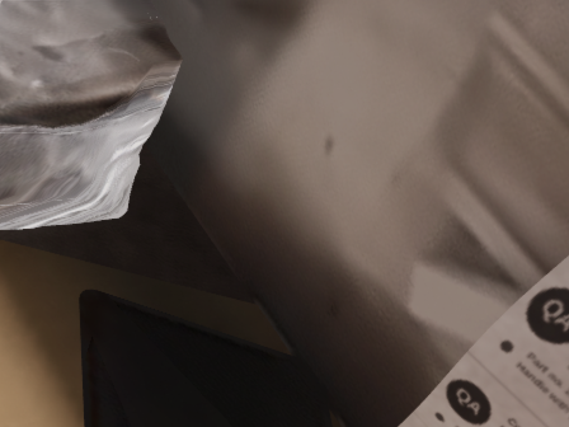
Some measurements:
Q1. what is distance of the surface at (224, 423) to the camera
A1. 20.3 in

Q2. Compare the depth of the surface at (161, 29) and the surface at (508, 356). Which is farther?
A2. the surface at (161, 29)

Q3. Range to the surface at (208, 359)?
A3. 21.2 in

Q4. dist the surface at (174, 364) to the surface at (161, 29)?
A4. 6.1 in

Q5. What depth does the camera see the surface at (140, 9) at?
A5. 21.7 in

